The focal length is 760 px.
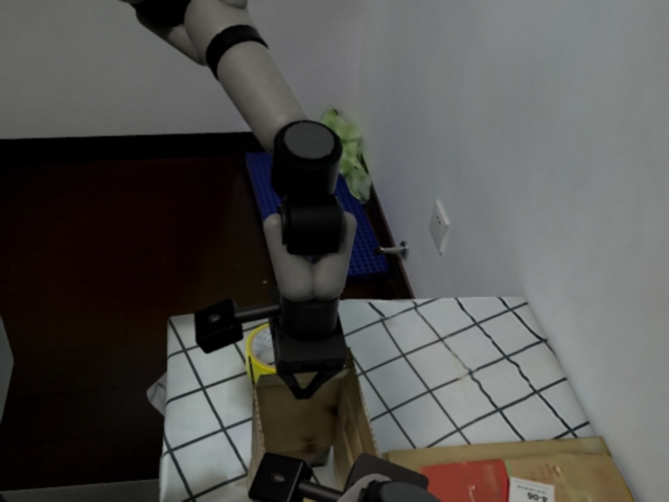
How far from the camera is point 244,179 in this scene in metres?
2.360

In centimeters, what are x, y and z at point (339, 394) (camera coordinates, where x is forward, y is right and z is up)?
(89.6, 0.6, -16.9)

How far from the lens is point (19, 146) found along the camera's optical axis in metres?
2.285

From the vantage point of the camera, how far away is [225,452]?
1006mm

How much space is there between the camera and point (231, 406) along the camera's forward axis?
41.81 inches

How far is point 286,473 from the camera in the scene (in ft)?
2.084

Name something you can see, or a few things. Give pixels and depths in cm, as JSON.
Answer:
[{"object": "wall power outlet", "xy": [439, 235], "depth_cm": 167.1}]

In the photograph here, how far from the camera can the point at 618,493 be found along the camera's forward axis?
0.984 meters

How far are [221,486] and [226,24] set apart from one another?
22.18 inches

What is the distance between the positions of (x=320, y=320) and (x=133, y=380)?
1.149 m

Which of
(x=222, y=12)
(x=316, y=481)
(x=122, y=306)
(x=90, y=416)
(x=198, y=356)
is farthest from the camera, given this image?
(x=122, y=306)

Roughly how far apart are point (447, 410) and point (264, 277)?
3.362 feet

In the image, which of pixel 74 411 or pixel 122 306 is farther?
pixel 122 306

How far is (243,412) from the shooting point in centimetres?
105.6

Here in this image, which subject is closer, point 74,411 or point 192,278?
point 74,411

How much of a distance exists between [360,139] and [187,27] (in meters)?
1.545

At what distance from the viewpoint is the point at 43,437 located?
1.616m

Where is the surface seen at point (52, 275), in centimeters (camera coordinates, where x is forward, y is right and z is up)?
(197.8, -73.0, -6.4)
